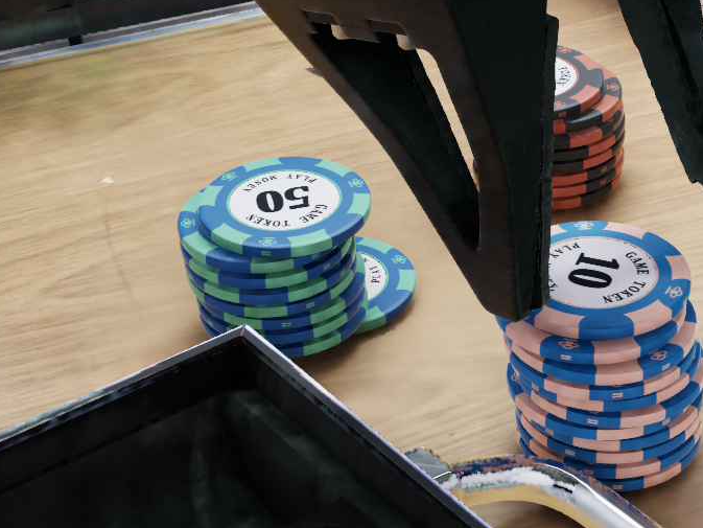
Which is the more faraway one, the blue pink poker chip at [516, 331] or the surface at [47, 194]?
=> The surface at [47, 194]
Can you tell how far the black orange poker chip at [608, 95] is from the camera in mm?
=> 463 millimetres
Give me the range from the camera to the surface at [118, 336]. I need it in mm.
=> 429 millimetres
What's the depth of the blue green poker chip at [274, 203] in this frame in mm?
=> 413 millimetres
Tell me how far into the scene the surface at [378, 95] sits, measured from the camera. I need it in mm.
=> 339 millimetres
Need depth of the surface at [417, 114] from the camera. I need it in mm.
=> 342 millimetres
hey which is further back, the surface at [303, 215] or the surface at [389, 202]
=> The surface at [389, 202]
